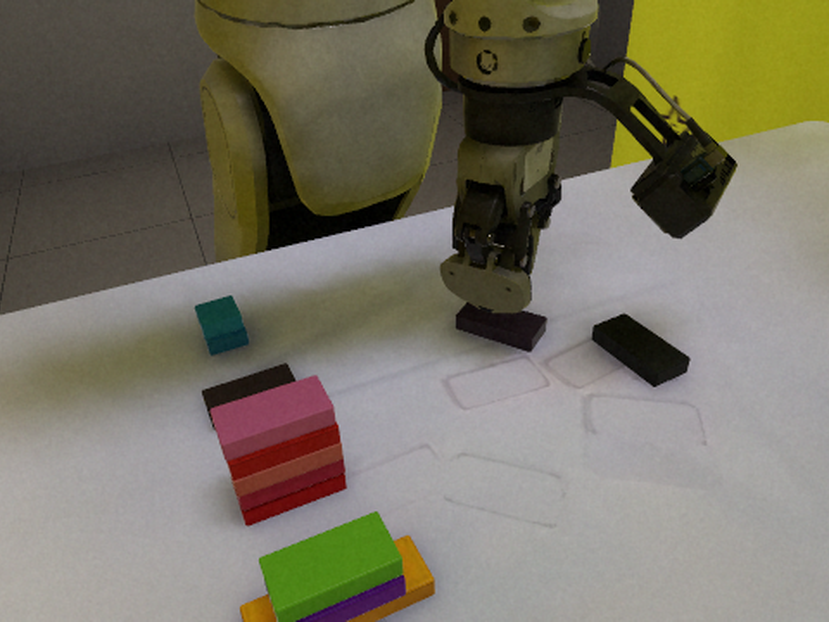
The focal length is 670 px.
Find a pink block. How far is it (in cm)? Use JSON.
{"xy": [237, 429], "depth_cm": 33.6}
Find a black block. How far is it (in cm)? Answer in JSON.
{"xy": [657, 368], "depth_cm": 42.6}
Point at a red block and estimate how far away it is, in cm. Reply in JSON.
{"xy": [313, 439], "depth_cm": 34.9}
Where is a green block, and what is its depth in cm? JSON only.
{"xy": [292, 571], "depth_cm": 29.7}
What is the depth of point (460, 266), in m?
0.428
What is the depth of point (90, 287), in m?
2.001
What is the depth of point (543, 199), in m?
0.439
